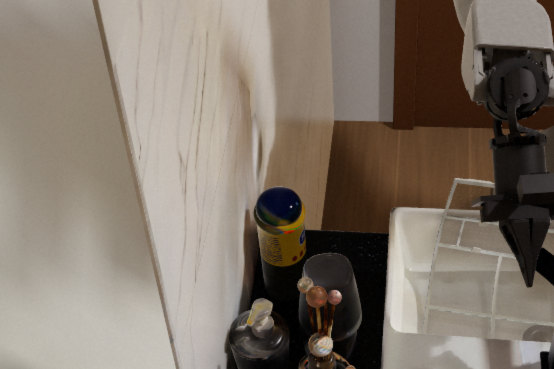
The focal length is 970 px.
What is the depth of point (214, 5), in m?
1.038
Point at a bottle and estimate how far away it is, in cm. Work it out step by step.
Position in the image: (285, 263)
Edge pixels: (261, 253), (305, 250)
Apparent span = sqrt((305 - 261)**2 + (253 - 250)**2) = 44 px
Real span ~ 6.4 cm
Depth = focal length * real span / apparent span = 970 * 6.4 / 44 = 141.1 cm
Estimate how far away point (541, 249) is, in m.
1.102
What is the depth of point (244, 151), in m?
1.307
